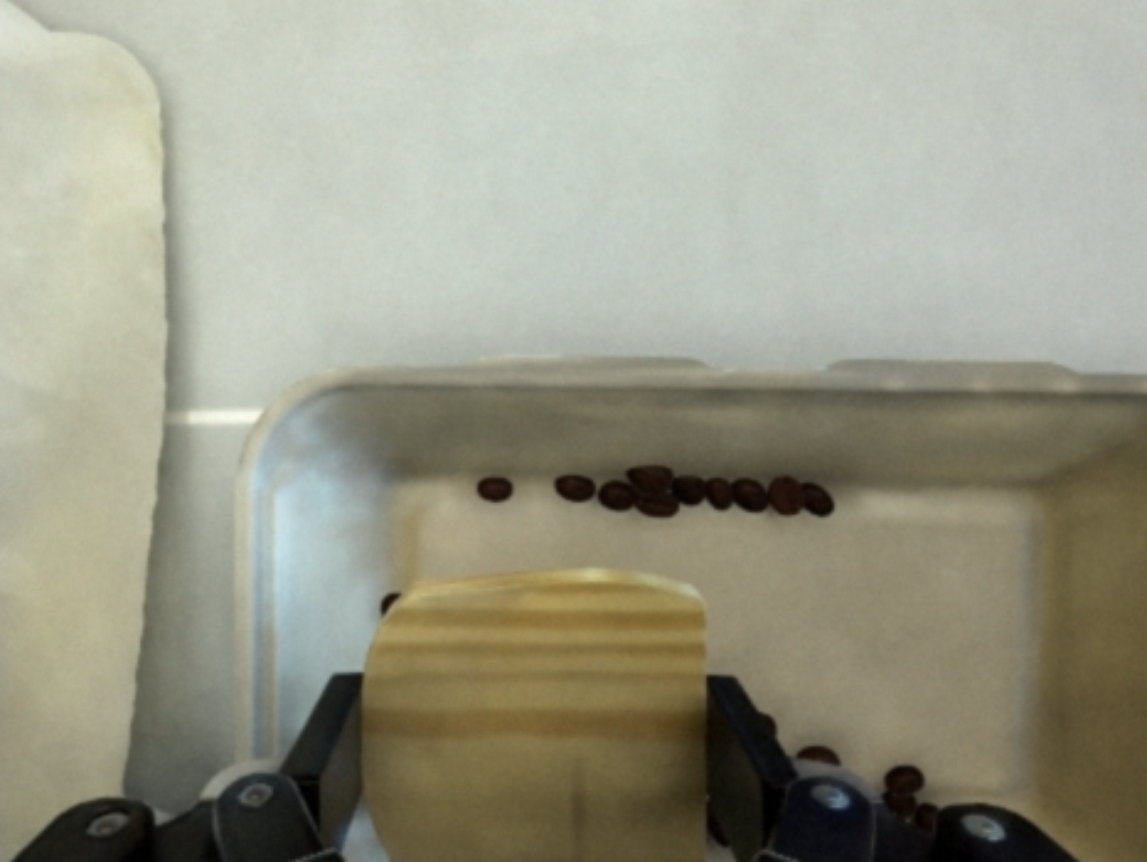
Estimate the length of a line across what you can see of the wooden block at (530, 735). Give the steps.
Real size ≈ 6.7 cm
Opposite edges: (361, 735), (705, 735)
Size in pixels = 705 - 361 = 344 px
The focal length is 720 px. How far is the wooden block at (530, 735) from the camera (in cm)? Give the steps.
Distance from the camera = focal length * real size / size in pixels = 720 * 6.7 / 344 = 14.0 cm
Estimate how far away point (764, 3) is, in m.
0.199
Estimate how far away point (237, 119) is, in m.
0.202
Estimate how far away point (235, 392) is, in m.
0.204
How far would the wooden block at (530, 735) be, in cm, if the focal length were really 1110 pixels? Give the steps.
Distance from the camera = focal length * real size / size in pixels = 1110 * 6.7 / 344 = 21.6 cm
